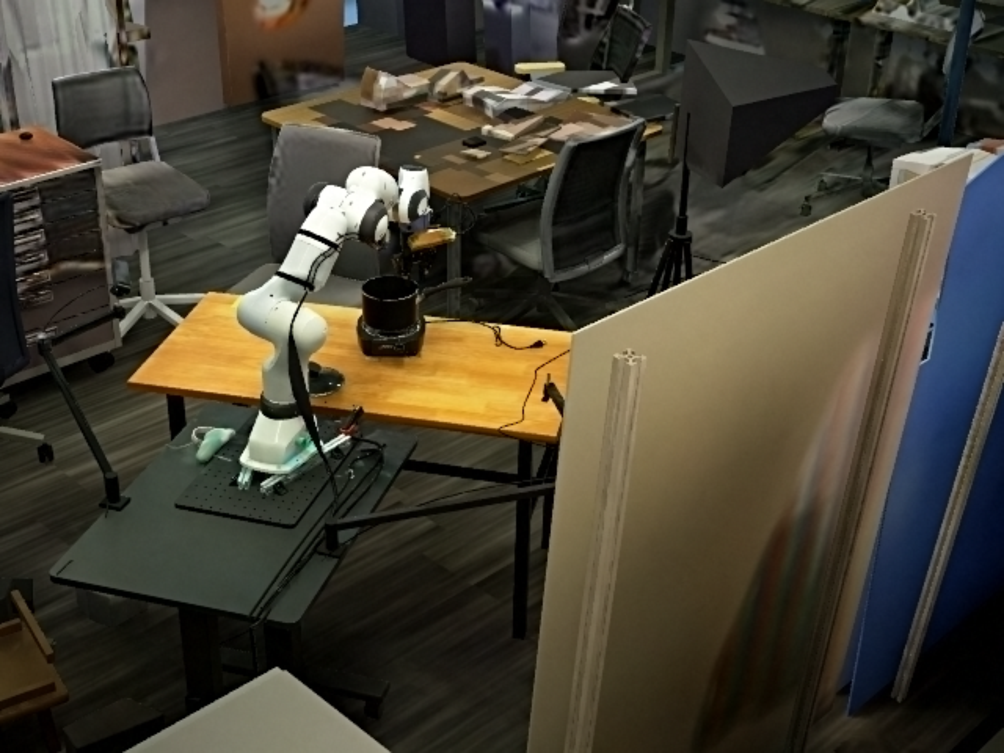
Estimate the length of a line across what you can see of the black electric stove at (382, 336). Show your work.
True size ≈ 19.3 cm
Edges: (357, 338), (424, 333)
Apparent size = √((424 - 357)² + (338 - 333)²) = 67 px
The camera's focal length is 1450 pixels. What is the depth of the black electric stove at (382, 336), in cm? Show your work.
Distance = focal length · true size / apparent size = 1450 · 19.3 / 67 = 417.7 cm
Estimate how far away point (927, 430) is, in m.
3.650
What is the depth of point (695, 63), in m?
4.076
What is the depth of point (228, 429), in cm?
372.7
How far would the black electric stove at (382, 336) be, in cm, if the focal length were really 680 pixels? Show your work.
Distance = focal length · true size / apparent size = 680 · 19.3 / 67 = 195.9 cm
